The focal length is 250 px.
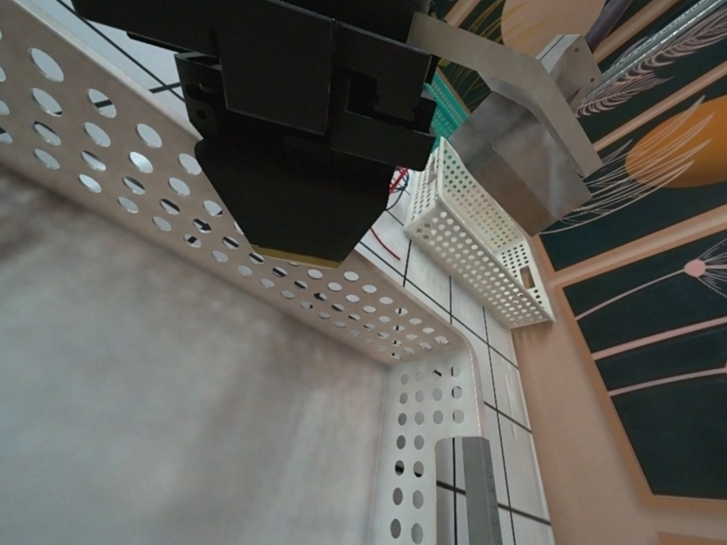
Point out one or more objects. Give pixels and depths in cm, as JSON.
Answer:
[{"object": "large white basket", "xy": [476, 274], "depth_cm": 39.7}]

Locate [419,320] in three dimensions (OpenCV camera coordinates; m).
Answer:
(0.076, 0.060, 0.315)

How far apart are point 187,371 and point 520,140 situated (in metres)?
0.177

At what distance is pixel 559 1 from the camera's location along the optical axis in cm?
59.6

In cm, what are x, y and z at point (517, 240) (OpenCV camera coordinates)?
(39.3, -8.2, 59.1)

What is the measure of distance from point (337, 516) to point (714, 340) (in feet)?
1.566

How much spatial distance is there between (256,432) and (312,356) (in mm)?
54

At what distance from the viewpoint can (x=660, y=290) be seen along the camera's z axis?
0.342 meters

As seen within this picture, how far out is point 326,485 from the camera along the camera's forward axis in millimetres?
162

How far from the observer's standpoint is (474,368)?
0.176 meters

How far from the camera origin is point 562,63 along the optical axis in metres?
0.082

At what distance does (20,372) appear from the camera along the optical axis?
0.363 ft

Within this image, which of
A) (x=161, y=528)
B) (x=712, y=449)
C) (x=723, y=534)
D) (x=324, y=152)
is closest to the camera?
(x=324, y=152)

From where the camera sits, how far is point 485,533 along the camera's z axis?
12.5 cm

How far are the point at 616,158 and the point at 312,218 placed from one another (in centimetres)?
77.9

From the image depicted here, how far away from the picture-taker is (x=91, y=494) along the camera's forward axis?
0.109m

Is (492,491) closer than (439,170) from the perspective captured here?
Yes
